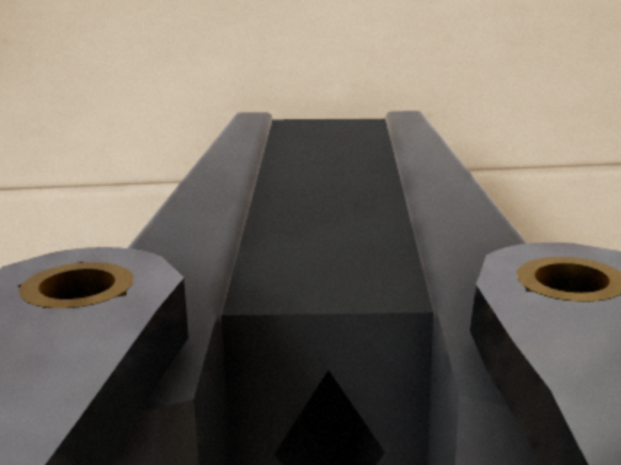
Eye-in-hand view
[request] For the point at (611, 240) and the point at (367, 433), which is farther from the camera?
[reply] The point at (611, 240) is farther.
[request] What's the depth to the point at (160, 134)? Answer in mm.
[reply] I'd say 139 mm.
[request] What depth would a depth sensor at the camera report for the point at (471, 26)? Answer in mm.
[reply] The depth is 147 mm.
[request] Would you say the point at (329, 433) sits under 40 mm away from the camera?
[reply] nope
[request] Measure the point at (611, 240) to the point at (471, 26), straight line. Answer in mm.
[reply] My estimate is 44 mm.
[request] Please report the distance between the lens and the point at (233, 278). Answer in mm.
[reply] Depth: 62 mm.
